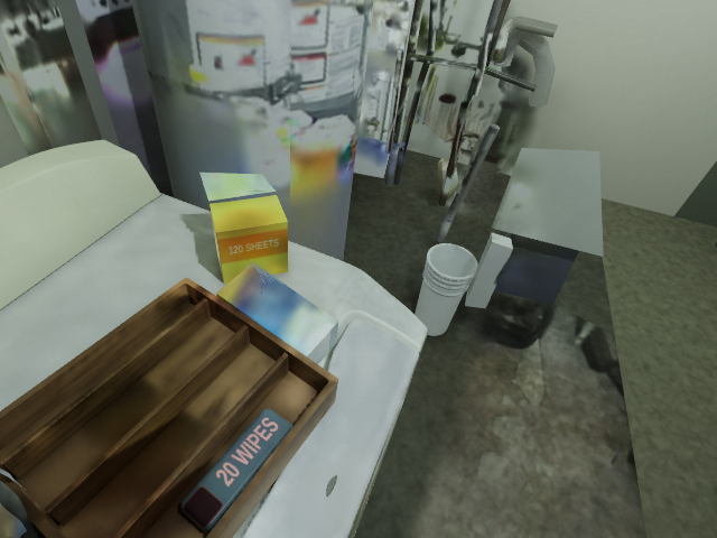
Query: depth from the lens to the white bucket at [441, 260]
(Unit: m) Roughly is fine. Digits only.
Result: 1.78
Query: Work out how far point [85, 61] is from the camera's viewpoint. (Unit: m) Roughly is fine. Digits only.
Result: 1.14
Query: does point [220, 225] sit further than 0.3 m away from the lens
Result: yes
